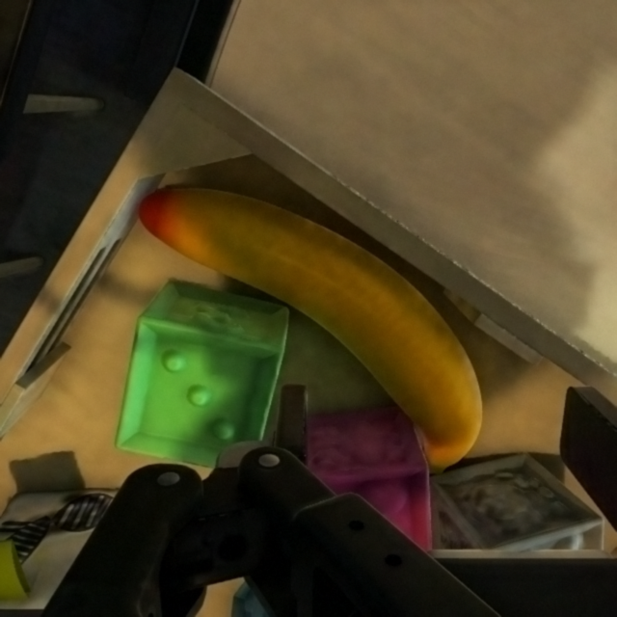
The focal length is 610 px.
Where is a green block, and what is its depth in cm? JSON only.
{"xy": [218, 348], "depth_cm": 22.5}
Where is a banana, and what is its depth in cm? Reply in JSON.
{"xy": [254, 237], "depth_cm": 23.0}
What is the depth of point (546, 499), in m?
0.263
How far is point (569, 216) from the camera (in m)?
0.271
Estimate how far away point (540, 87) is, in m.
0.256
